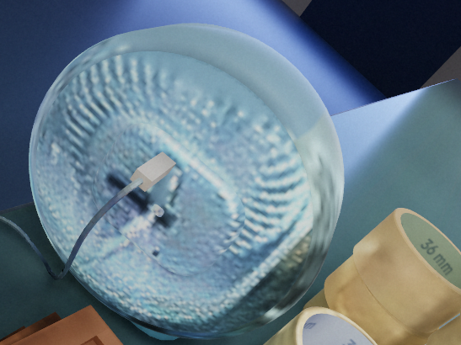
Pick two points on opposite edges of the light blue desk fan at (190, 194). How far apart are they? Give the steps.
True size ≈ 15.7 cm
Opposite edges: (162, 26), (214, 338)
Size in pixels = √((214 - 162)² + (338 - 26)²) = 316 px
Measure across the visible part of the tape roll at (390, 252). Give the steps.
True size ≈ 8.2 cm
Opposite edges: (375, 227), (455, 316)
Size in pixels = √((455 - 375)² + (316 - 227)²) = 120 px
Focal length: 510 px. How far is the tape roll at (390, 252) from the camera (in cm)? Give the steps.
Distance = focal length × true size / size in pixels = 510 × 8.2 / 120 = 34.9 cm
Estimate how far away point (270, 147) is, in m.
0.216
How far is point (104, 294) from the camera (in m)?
0.286
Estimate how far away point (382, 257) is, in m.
0.354
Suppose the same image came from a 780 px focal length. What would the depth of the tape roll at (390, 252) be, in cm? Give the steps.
Distance = focal length × true size / size in pixels = 780 × 8.2 / 120 = 53.3 cm
